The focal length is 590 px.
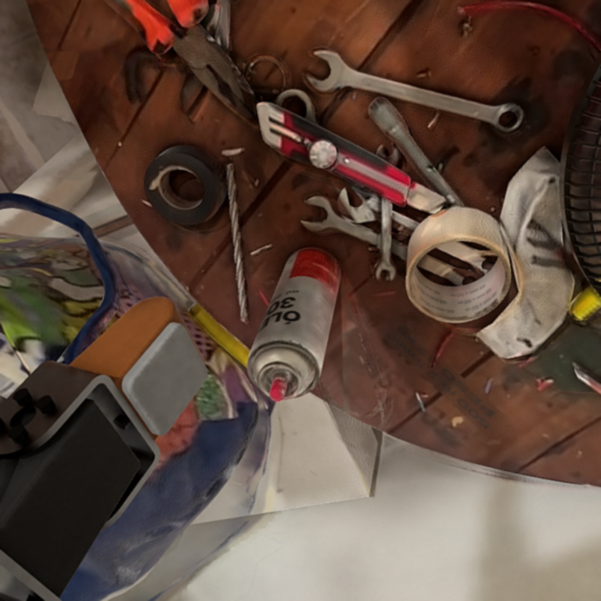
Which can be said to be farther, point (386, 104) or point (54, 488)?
point (386, 104)

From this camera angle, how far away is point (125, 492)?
0.509ft

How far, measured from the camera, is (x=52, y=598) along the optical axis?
0.13 meters

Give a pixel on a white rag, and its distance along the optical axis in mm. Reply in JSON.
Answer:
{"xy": [539, 181], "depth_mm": 458}

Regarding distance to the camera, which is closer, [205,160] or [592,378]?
[205,160]

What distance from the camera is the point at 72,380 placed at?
0.14m

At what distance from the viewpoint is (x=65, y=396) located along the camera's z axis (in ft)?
0.45

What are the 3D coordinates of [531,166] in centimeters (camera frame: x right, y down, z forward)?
(17.9, -10.4, 45.8)

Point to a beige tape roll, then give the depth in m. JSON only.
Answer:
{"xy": [479, 224], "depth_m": 0.466}

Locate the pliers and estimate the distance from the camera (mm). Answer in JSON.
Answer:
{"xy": [214, 66], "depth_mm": 459}

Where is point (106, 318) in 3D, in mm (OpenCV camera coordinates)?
(-141, 13, 431)

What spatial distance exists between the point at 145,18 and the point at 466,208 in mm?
289

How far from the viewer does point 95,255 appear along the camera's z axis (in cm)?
47.0

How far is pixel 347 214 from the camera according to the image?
1.652 feet

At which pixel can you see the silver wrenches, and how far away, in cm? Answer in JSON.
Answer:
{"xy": [328, 224], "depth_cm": 52.1}

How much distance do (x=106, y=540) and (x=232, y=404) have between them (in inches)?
7.21

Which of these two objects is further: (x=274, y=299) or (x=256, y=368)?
(x=274, y=299)

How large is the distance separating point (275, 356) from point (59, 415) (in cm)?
27.7

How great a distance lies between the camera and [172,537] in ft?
2.06

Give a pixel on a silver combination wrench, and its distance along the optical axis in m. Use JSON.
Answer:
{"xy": [404, 94], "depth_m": 0.457}

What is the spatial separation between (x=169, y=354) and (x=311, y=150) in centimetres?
33.5

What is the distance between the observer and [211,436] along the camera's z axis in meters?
0.60
